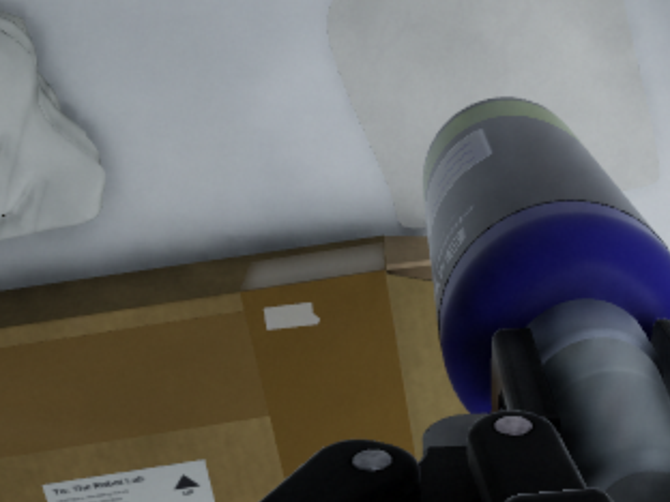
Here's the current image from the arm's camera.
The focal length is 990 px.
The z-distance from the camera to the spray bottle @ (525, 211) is 7 inches.
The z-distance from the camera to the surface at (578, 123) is 18 inches.
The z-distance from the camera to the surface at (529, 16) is 18 inches.
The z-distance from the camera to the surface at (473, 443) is 5 inches.
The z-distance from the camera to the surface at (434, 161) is 11 inches.
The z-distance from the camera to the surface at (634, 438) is 5 inches.
